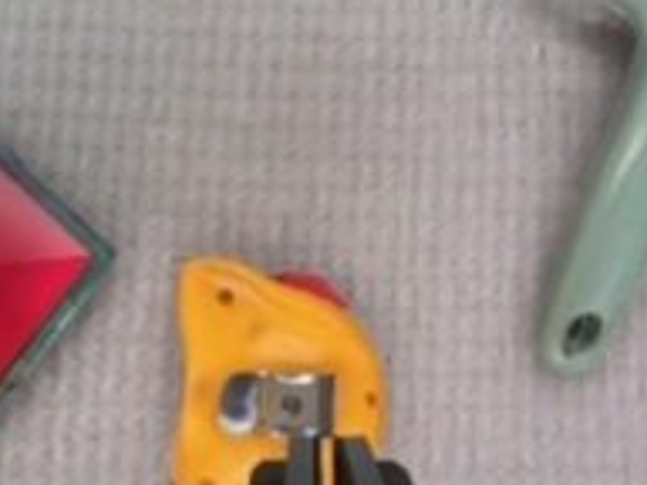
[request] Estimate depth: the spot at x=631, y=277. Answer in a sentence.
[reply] The camera sees the spot at x=631, y=277 at a depth of 0.266 meters.
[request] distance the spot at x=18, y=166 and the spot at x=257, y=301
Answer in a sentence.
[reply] A string stretched from the spot at x=18, y=166 to the spot at x=257, y=301 would measure 0.097 meters.
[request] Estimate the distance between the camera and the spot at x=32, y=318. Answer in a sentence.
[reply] Measured from the camera, the spot at x=32, y=318 is 0.260 meters away.
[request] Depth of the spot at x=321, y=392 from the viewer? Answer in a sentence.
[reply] The spot at x=321, y=392 has a depth from the camera of 0.239 meters.
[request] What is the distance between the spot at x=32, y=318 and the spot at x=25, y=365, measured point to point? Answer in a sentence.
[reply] Taking depth into account, the spot at x=32, y=318 and the spot at x=25, y=365 are 0.015 meters apart.
